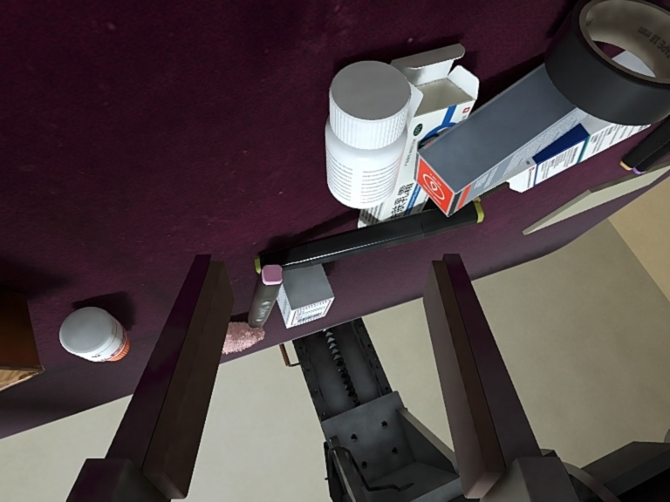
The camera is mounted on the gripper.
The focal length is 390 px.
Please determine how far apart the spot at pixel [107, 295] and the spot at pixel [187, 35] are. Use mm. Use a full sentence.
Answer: A string stretched from the spot at pixel [107, 295] to the spot at pixel [187, 35] would measure 178 mm.
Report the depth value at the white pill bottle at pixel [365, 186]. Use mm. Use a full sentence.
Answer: The camera sees the white pill bottle at pixel [365, 186] at a depth of 166 mm.
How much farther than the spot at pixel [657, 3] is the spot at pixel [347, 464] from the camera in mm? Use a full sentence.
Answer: The depth gap between the spot at pixel [657, 3] and the farther spot at pixel [347, 464] is 362 mm.
